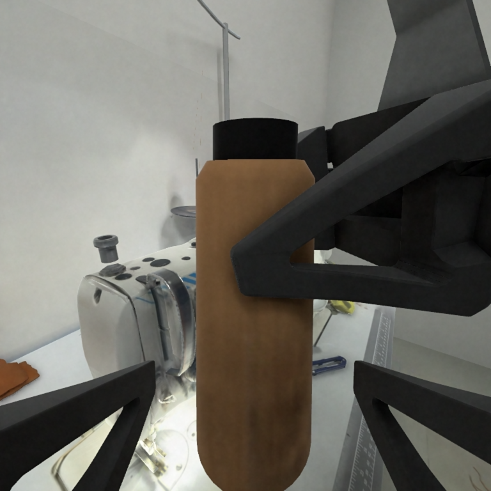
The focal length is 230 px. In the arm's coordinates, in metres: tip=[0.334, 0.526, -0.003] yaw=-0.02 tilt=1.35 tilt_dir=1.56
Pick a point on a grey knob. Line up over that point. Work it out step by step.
Grey knob: pixel (108, 244)
Spot straight below the gripper: (253, 448)
Gap right in the image ≈ -0.111 m
Gap up in the image ≈ 0.093 m
Image right, in the arm's axes = (cos(yaw), sin(yaw)) = (cos(-0.02), sin(-0.02)) = (1.000, -0.020)
Image up, in the arm's axes = (-sin(yaw), cos(yaw)) = (0.020, 1.000)
Move = gap right × image right + gap up × image up = -0.111 × (1.000, -0.020) + 0.093 × (0.020, 1.000) = (-0.109, 0.095) m
Target = tip + move = (0.334, 0.526) + (-0.109, 0.095) = (0.225, 0.621) m
Distance to move = √((-0.109)² + 0.095²) = 0.145 m
Lined up already (within 0.02 m)? 0.145 ≥ 0.02, so no
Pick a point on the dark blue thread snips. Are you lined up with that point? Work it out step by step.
Dark blue thread snips: pixel (331, 359)
Spot straight below the gripper: (253, 448)
Gap right in the image ≈ 0.135 m
Gap up in the image ≈ 0.226 m
Image right, in the arm's axes = (cos(yaw), sin(yaw)) = (cos(-0.02), sin(-0.02)) = (1.000, -0.020)
Image up, in the arm's axes = (-sin(yaw), cos(yaw)) = (0.020, 1.000)
Move = gap right × image right + gap up × image up = 0.135 × (1.000, -0.020) + 0.226 × (0.020, 1.000) = (0.140, 0.223) m
Target = tip + move = (0.334, 0.526) + (0.140, 0.223) = (0.474, 0.749) m
Distance to move = √(0.140² + 0.223²) = 0.263 m
Lined up (within 0.02 m)? 0.263 ≥ 0.02, so no
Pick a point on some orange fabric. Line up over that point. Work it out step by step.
Orange fabric: pixel (30, 371)
Spot straight below the gripper: (253, 448)
Gap right in the image ≈ -0.334 m
Gap up in the image ≈ 0.200 m
Image right, in the arm's axes = (cos(yaw), sin(yaw)) = (cos(-0.02), sin(-0.02)) = (1.000, -0.020)
Image up, in the arm's axes = (-sin(yaw), cos(yaw)) = (0.020, 1.000)
Move = gap right × image right + gap up × image up = -0.334 × (1.000, -0.020) + 0.200 × (0.020, 1.000) = (-0.330, 0.207) m
Target = tip + move = (0.334, 0.526) + (-0.330, 0.207) = (0.004, 0.733) m
Distance to move = √((-0.330)² + 0.207²) = 0.390 m
Lined up already (within 0.02 m)? 0.390 ≥ 0.02, so no
